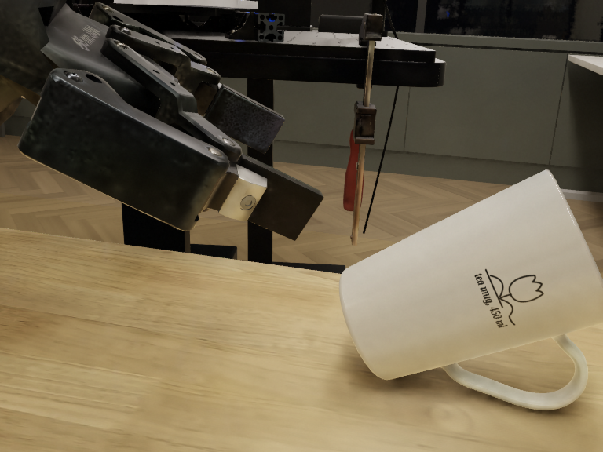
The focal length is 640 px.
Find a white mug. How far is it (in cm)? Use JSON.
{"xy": [485, 274], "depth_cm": 31.3}
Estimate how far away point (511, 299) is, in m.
0.310
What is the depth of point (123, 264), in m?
0.521
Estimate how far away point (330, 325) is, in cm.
43.5
